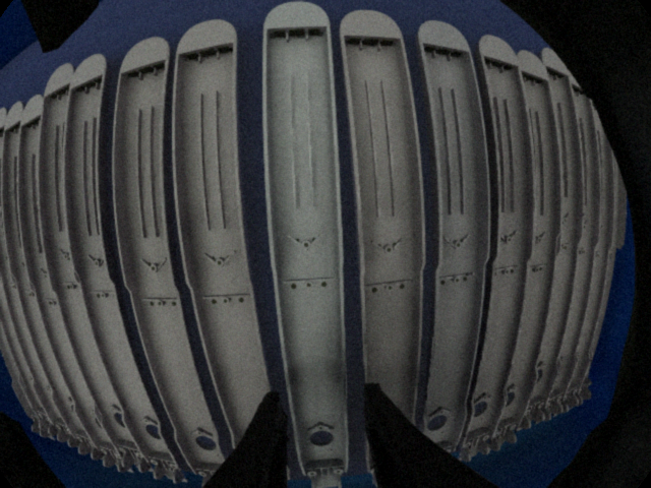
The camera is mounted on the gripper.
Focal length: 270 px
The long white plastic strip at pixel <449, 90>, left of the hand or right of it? Right.
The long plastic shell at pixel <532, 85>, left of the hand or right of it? Right.
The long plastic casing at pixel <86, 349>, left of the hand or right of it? Left.
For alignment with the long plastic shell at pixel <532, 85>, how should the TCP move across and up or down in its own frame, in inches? Right by 5.0 inches and up by 5.2 inches.
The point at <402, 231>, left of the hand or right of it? Right.
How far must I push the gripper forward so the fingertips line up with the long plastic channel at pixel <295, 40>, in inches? Roughly 2.4 inches.
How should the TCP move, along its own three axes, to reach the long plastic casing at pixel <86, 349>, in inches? Left by 5.5 inches, down by 0.6 inches and forward by 1.2 inches.
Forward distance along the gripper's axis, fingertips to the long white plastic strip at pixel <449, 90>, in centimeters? Roughly 5.7 centimeters.
